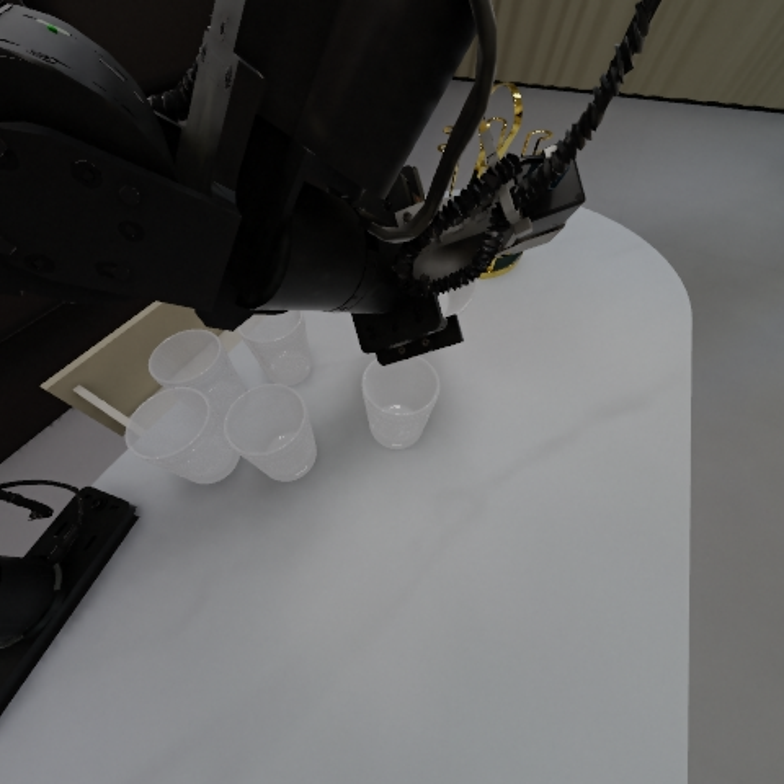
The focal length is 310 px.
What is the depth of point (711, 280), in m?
1.084
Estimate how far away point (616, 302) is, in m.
0.501
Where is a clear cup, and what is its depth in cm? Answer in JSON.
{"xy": [201, 454], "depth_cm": 29.9}
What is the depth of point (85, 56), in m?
0.080
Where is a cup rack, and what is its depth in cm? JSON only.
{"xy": [516, 108], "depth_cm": 40.4}
